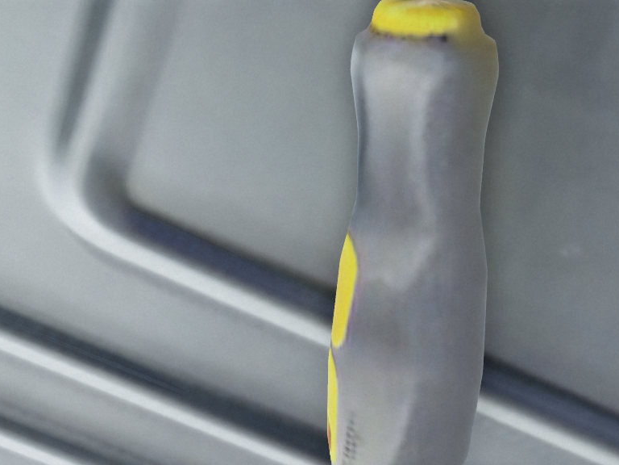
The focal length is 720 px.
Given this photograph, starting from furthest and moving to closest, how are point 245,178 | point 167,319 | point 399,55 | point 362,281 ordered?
point 167,319 → point 245,178 → point 362,281 → point 399,55

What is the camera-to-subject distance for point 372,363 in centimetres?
13.7

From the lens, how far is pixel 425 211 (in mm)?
125

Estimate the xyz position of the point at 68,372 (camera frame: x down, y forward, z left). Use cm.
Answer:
(3.5, 18.6, 6.1)

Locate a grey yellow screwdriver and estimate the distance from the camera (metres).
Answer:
(399, 377), 0.136 metres

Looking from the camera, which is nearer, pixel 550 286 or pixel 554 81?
pixel 554 81

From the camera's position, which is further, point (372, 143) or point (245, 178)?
point (245, 178)

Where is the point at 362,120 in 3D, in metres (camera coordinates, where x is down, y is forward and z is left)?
(-0.019, 0.125, -0.009)

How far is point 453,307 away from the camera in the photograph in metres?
0.131

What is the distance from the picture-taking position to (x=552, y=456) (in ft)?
0.598

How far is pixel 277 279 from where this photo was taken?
16.6 cm

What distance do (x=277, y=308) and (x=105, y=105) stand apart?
0.058 m

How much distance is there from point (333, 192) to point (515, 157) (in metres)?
0.038

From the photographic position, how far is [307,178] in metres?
0.153

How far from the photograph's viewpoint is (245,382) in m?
0.183

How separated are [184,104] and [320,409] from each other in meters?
0.085

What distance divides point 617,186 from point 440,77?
2.16 inches

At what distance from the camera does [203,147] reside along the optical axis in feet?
0.502
